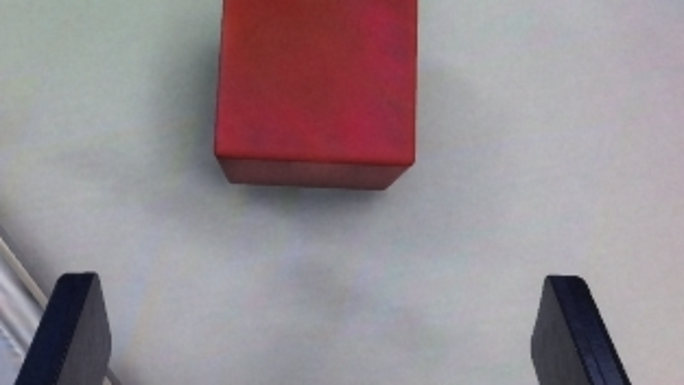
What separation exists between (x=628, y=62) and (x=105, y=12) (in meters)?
0.17

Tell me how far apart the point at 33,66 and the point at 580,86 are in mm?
175

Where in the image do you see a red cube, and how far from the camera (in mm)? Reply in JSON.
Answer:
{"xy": [291, 31], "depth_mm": 184}

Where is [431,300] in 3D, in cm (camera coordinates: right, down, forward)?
(2.7, 3.3, 22.9)

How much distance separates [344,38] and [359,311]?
8.6 cm

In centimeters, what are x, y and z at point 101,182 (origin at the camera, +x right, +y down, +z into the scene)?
(-7.4, -0.3, 22.5)

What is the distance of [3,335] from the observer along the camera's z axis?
0.20 meters

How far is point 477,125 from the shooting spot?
0.778ft

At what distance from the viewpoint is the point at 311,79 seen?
0.18m

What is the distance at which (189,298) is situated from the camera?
0.22 metres

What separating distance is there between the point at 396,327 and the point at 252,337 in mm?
44

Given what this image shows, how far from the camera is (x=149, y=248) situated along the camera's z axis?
0.22 metres

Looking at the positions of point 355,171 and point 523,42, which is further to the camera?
point 523,42

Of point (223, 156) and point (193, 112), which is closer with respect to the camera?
point (223, 156)

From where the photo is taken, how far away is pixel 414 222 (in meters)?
0.23

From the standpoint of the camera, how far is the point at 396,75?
0.18m

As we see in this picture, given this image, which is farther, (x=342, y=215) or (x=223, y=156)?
(x=342, y=215)

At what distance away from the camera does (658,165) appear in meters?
0.24
